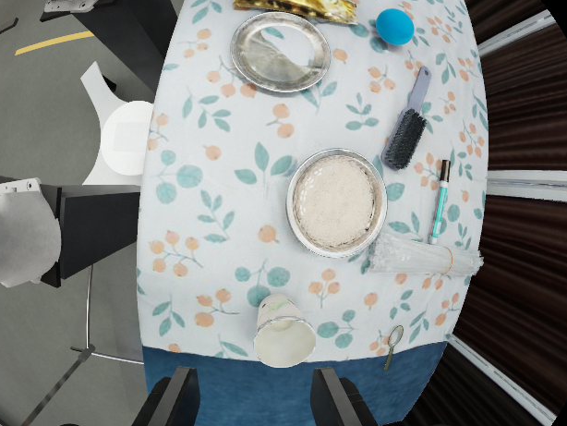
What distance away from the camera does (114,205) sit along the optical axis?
1.458ft

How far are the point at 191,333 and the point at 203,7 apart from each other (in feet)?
1.635

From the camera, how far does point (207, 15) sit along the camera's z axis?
0.276m

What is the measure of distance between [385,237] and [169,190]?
0.976ft

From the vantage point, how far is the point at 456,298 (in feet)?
1.269

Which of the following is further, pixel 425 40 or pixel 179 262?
pixel 425 40

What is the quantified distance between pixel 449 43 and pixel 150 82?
846 mm

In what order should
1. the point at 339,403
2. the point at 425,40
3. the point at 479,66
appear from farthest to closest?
1. the point at 479,66
2. the point at 425,40
3. the point at 339,403

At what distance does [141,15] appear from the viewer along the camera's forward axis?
1.074 feet

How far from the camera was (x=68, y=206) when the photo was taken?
0.286 metres

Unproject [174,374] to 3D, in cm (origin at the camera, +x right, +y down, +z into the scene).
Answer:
(-3.8, 5.9, 7.0)

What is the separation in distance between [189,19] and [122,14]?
0.621ft

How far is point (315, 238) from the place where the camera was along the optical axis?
0.307 meters

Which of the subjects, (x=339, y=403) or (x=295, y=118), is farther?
(x=295, y=118)

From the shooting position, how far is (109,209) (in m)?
0.426

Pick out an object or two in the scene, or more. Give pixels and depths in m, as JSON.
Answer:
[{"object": "paper cup", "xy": [293, 334], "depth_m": 0.306}, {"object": "blue ball", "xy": [390, 18], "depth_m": 0.265}, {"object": "steel plate", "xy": [253, 45], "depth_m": 0.293}, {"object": "brush", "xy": [395, 152], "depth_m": 0.309}, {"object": "steel bowl", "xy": [352, 249], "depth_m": 0.303}]

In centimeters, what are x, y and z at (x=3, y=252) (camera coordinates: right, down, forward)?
(-34.2, 4.7, 15.9)

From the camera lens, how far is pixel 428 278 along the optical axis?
1.219 feet
